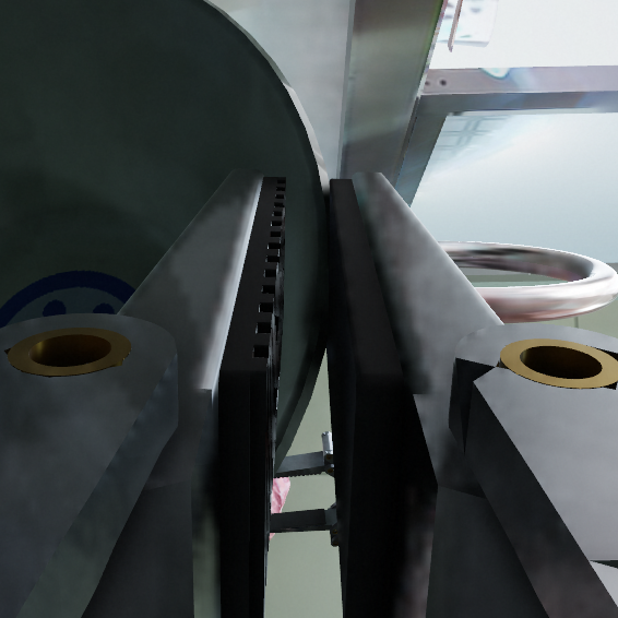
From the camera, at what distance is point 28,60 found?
14.4 cm

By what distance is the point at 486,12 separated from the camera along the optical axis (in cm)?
84.9

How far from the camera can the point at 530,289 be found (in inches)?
20.34

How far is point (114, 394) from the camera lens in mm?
37

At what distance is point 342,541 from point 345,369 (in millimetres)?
13

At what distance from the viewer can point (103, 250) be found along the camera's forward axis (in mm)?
160

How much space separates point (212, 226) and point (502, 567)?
5.0 cm

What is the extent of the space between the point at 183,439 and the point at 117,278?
121 mm

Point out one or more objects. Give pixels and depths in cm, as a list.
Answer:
- steel faucet spout (590,290): 53.2 cm
- thin rod (452,36): 74.6 cm

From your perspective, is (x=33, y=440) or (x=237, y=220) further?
(x=237, y=220)

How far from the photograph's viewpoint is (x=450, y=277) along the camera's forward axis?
0.223 feet

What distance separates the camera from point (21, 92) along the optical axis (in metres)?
0.148

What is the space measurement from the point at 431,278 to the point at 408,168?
3.273 ft

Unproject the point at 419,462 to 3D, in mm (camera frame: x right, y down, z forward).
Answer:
(6, 8, 45)

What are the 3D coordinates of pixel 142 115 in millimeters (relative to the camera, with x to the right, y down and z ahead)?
(-30, -35, 146)

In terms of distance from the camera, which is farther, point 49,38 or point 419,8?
point 419,8

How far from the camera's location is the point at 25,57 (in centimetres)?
14.3
